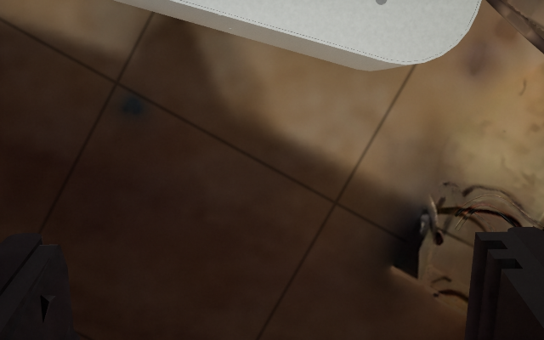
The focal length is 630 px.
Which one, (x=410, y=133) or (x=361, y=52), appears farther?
(x=410, y=133)

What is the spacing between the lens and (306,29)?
697 millimetres

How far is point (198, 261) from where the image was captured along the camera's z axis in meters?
1.05

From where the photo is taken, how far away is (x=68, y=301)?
0.07 meters

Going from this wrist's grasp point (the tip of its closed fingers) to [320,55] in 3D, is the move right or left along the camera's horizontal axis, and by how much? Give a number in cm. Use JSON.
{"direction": "right", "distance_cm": 6.7}

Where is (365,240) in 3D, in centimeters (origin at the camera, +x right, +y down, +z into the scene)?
(15.5, 11.7, 104.7)

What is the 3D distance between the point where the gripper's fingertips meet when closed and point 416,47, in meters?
0.67

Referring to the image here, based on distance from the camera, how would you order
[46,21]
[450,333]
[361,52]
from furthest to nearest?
[450,333] > [46,21] > [361,52]

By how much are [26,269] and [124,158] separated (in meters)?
0.99

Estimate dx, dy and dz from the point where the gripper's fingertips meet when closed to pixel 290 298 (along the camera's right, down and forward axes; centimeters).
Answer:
(3.0, 20.1, 99.0)

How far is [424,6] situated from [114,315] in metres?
0.71

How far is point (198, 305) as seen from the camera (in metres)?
1.06

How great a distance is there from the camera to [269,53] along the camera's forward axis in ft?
3.31

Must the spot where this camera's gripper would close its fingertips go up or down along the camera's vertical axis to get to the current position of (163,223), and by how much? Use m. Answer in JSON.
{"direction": "down", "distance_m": 0.073}

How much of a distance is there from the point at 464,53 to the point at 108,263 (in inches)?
26.47

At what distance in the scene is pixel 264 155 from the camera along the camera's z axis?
1029 mm

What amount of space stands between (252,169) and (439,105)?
0.32 meters

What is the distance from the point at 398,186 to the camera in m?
1.03

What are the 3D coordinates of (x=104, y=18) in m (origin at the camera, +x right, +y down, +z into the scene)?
(-0.265, -0.240, 1.002)

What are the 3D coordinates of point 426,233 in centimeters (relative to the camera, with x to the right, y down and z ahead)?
(25.4, 10.4, 104.5)

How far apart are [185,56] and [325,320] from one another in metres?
0.49

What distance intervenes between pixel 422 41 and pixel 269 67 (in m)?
0.36

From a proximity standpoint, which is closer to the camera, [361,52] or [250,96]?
[361,52]

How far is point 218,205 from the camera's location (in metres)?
1.04

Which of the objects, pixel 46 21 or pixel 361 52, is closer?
pixel 361 52

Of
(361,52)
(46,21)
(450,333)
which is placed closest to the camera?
(361,52)

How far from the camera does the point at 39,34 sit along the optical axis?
100.5 centimetres
